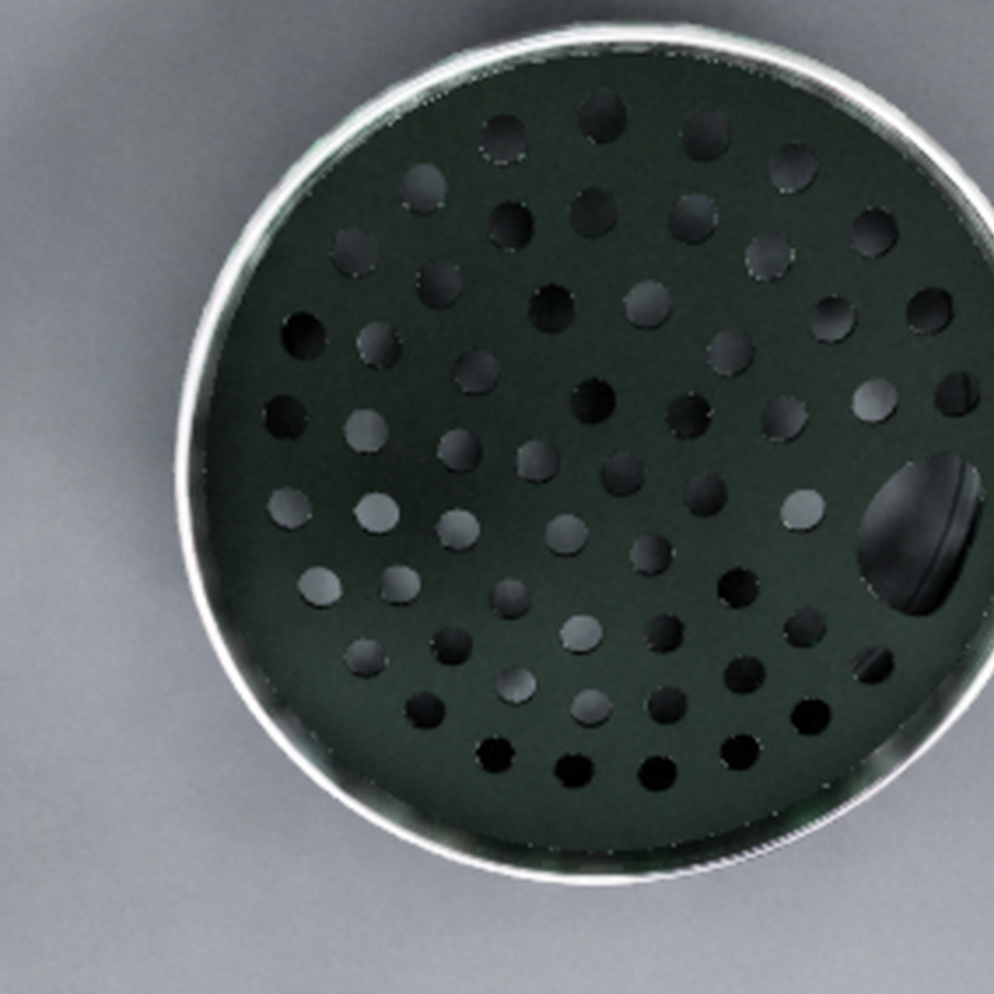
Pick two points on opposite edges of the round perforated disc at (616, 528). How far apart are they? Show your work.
True span ≈ 8.4 cm
Edge pixels: (616, 52), (616, 849)
Span in the image = 849 - 52 = 797 px
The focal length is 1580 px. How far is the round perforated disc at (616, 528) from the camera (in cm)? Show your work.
Distance from the camera = focal length * true span / span in the image = 1580 * 8.4 / 797 = 16.7 cm
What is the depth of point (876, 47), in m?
0.18
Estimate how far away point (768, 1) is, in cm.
17.5
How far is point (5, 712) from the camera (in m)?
0.21
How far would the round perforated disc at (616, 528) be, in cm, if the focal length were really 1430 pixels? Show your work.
Distance from the camera = focal length * true span / span in the image = 1430 * 8.4 / 797 = 15.1 cm
